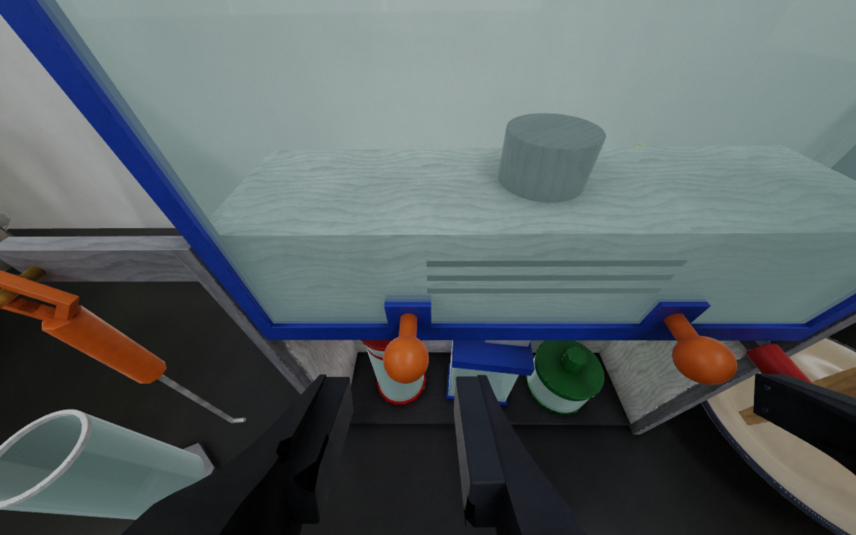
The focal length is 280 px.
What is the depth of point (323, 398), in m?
0.109
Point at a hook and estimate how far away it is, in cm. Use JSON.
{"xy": [83, 334], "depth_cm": 13.7}
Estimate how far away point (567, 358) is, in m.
0.286
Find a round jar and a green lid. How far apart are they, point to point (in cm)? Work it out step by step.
Round jar: pixel (542, 396), depth ≈ 30.7 cm
Green lid: pixel (577, 374), depth ≈ 29.2 cm
Offset across the image ≈ 4.1 cm
Depth offset = 30.7 - 29.2 = 1.5 cm
Distance = sqrt(offset across the image^2 + depth offset^2) = sqrt(4.1^2 + 1.5^2) = 4.4 cm
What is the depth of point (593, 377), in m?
0.290
